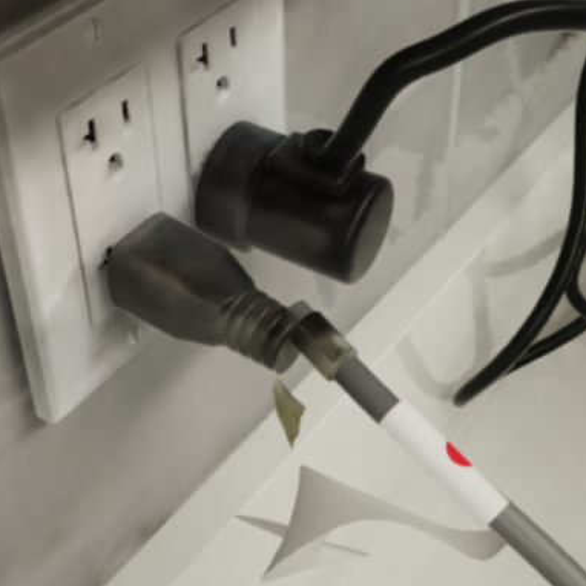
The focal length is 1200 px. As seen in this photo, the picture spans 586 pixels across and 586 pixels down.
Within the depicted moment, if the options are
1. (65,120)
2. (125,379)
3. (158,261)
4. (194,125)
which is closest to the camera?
(65,120)

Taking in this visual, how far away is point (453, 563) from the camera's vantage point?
551 millimetres

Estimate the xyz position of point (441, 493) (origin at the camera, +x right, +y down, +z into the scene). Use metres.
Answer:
(0.072, 0.098, 0.584)

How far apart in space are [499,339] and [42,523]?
33.9cm

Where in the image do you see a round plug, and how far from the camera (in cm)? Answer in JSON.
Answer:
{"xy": [273, 195], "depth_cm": 33.6}

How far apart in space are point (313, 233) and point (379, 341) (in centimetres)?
18.8

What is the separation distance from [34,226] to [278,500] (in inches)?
8.10

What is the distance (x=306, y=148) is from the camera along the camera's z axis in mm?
328

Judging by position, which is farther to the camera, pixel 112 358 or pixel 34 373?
pixel 112 358

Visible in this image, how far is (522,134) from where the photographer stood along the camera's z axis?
613 mm

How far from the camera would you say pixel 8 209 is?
28.5 cm

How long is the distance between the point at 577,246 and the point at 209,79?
0.263 meters

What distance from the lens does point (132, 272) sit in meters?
0.312

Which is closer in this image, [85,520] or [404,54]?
[404,54]

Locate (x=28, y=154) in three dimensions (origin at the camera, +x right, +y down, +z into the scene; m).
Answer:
(-0.062, -0.032, 0.283)

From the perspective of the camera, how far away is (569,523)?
1.867ft

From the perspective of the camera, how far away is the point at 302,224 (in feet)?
1.093

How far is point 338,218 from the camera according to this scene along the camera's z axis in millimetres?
329
